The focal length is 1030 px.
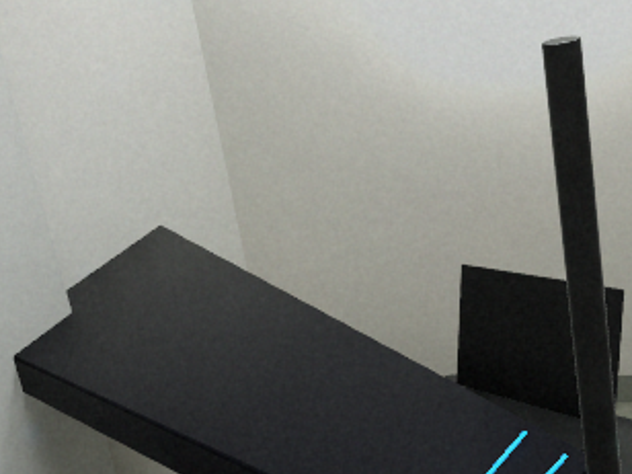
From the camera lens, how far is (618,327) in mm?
1673

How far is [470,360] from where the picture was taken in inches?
75.44

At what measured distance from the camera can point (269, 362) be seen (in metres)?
1.97

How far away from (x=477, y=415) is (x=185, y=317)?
0.88 metres

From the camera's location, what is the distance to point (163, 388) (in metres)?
1.93

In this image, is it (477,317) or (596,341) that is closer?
(596,341)

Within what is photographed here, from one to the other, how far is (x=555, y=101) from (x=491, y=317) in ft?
3.35

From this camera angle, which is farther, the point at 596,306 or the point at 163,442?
the point at 163,442

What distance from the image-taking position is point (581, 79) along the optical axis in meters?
0.89

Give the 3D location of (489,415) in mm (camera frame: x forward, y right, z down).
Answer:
(1614, 271, 281)

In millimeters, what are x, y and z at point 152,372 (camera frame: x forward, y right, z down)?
(2021, -326, 271)

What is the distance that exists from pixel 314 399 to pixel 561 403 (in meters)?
0.42

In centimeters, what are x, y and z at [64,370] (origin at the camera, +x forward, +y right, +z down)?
(211.6, -52.8, 28.0)

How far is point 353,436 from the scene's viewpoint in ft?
5.32

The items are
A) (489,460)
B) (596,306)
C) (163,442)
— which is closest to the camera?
(596,306)

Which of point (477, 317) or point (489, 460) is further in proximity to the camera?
point (477, 317)

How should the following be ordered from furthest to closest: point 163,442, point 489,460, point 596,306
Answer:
point 163,442 → point 489,460 → point 596,306

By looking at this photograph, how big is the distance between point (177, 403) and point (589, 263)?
108.9 cm

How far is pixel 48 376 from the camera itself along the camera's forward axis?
6.963ft

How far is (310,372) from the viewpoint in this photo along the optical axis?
1889mm

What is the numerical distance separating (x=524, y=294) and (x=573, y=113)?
95.6 cm

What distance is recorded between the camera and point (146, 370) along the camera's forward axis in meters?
2.04

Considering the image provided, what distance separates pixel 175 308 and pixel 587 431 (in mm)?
1501
